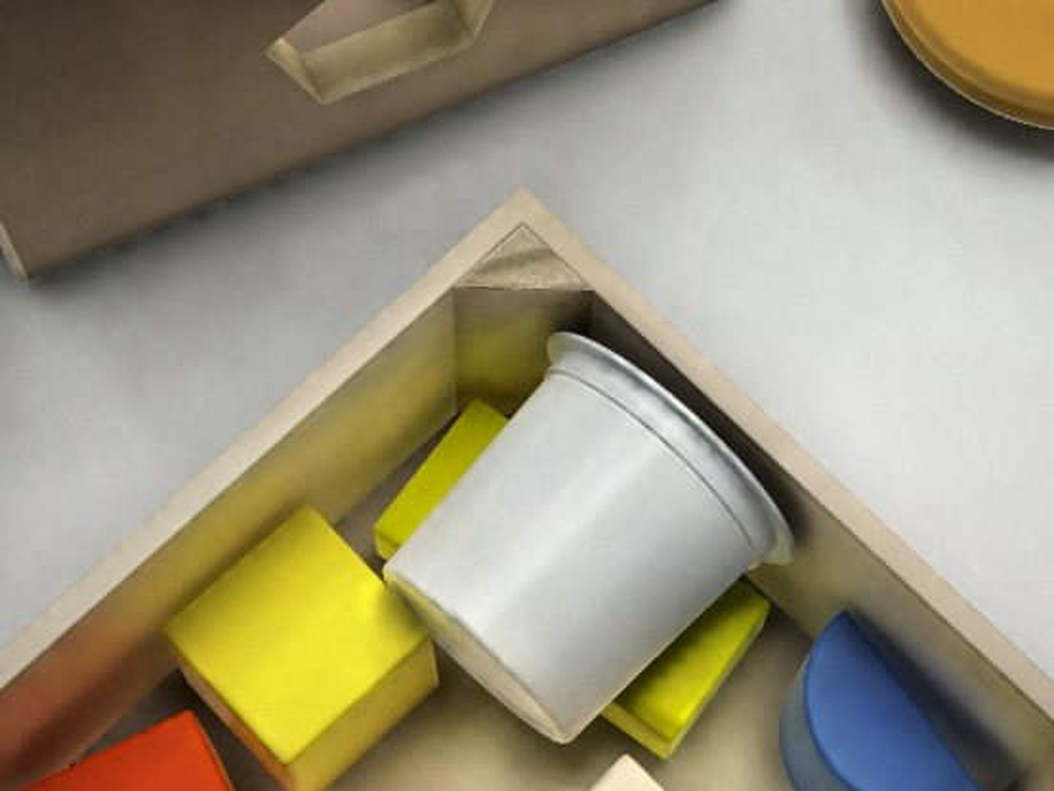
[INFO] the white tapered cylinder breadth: 4.0 cm
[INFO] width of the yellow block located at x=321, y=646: 3.4 cm
